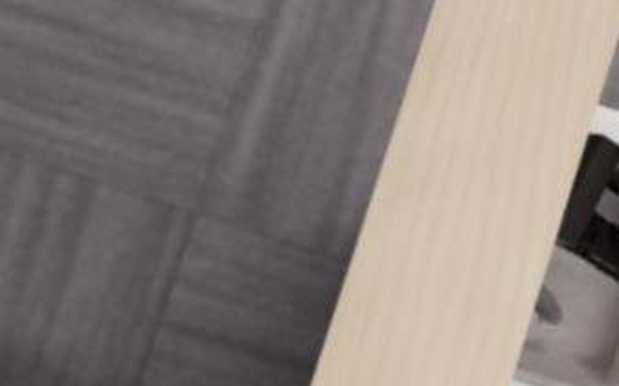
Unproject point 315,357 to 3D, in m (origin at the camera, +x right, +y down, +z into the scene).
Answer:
(0.009, 0.259, 1.759)

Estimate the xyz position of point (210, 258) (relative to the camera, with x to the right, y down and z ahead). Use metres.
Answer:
(-0.161, 0.106, 1.807)

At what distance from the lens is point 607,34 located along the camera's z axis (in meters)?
0.685

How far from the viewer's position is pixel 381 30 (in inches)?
71.43

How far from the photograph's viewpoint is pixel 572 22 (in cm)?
69.0

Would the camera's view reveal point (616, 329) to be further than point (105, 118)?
No

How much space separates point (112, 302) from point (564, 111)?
125.6 cm

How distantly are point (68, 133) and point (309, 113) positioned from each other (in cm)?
41.2

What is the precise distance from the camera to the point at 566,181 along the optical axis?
26.66 inches

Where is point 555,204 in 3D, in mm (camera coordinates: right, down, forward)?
(147, 7, 676)

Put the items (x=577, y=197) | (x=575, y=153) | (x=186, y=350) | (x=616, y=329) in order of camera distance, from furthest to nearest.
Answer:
(x=186, y=350), (x=616, y=329), (x=577, y=197), (x=575, y=153)

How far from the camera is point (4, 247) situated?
1.864 meters

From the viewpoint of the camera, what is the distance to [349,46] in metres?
1.819

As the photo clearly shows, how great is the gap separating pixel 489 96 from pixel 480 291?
0.119 meters

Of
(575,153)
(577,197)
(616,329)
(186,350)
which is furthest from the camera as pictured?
(186,350)

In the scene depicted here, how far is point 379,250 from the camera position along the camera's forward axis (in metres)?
0.689

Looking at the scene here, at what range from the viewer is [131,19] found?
188.4 centimetres

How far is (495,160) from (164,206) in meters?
1.199

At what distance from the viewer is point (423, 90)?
0.698 meters

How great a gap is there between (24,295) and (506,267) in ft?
4.327

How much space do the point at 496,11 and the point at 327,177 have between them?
1104mm

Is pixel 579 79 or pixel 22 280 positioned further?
pixel 22 280
